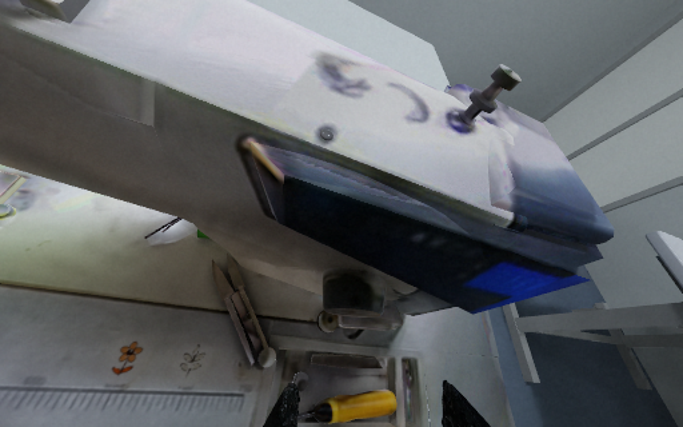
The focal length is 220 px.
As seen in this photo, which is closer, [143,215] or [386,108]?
[386,108]

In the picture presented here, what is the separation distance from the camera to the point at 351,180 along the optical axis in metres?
0.098

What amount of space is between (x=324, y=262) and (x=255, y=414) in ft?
0.534

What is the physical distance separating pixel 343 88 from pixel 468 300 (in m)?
0.172

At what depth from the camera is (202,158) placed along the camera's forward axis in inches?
3.61

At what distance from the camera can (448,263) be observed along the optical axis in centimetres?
13.6

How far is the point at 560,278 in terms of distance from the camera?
0.154m

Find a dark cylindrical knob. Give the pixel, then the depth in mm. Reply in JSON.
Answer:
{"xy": [363, 296], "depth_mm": 159}

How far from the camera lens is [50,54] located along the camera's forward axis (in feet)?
0.227

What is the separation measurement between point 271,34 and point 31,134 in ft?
0.347

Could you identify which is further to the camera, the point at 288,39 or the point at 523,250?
the point at 523,250

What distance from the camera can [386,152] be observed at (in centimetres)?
9.9

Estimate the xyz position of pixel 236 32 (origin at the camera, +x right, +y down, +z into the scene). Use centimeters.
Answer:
(-4.4, -7.6, 9.2)

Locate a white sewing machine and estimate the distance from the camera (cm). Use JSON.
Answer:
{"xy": [131, 120], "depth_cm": 7.8}

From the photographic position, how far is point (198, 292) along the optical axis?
8.90 inches

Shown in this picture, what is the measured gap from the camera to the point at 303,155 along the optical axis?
0.093 m

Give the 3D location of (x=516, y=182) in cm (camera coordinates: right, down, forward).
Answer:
(9.0, -1.6, 11.2)

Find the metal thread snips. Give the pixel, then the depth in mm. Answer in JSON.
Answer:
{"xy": [246, 315], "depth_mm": 229}

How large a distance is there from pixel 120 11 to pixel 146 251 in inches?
8.81

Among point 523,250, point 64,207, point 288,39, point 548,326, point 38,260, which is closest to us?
point 288,39
